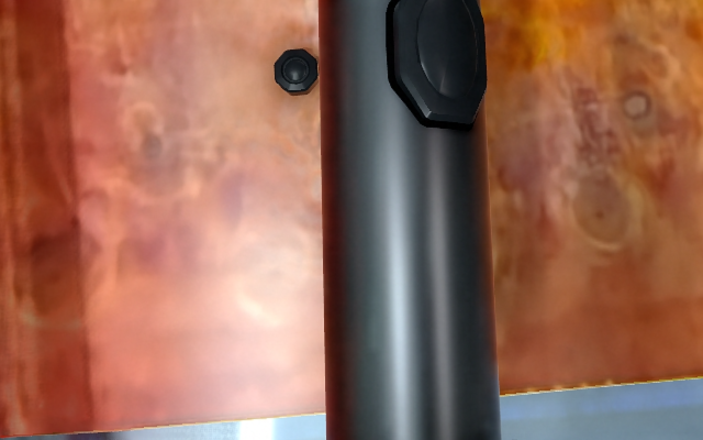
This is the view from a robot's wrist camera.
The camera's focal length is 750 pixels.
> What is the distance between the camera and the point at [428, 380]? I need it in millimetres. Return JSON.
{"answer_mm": 99}
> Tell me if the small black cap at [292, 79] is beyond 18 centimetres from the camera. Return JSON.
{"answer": true}
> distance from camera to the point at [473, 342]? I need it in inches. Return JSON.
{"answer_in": 4.0}
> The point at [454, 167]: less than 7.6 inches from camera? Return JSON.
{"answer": true}
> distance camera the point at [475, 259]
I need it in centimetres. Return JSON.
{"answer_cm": 10.5}
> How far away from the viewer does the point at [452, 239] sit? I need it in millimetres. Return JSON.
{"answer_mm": 103}
